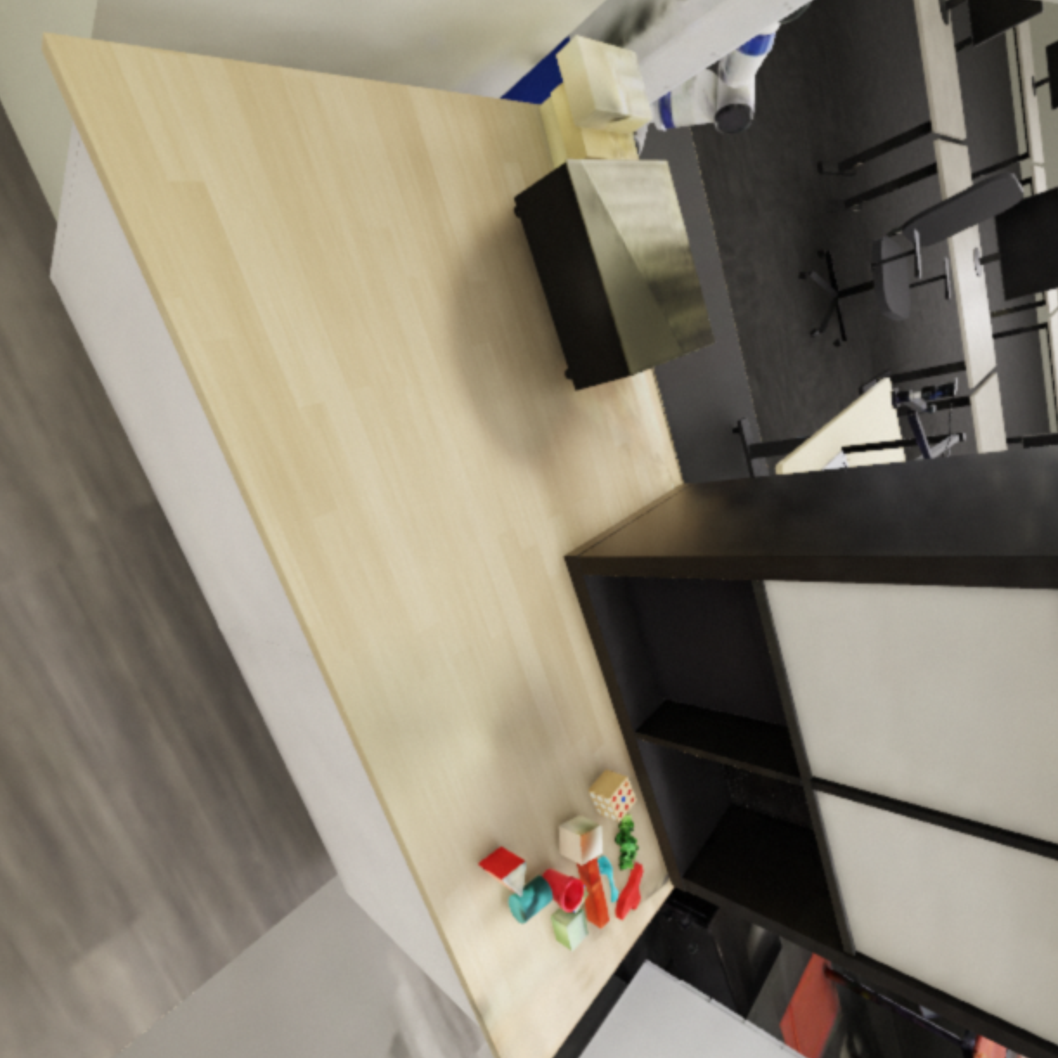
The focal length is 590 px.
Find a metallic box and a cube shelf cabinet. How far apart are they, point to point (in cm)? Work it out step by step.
Metallic box: pixel (648, 331), depth: about 100.5 cm
Cube shelf cabinet: pixel (1027, 793), depth: about 68.8 cm
Difference across the image: about 75.9 cm
Depth difference = 100.5 - 68.8 = 31.7 cm
Distance = sqrt(difference across the image^2 + depth difference^2) = sqrt(75.9^2 + 31.7^2) = 82.3 cm
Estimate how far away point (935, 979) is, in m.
0.889
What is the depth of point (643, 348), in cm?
99.3
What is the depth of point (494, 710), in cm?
97.0
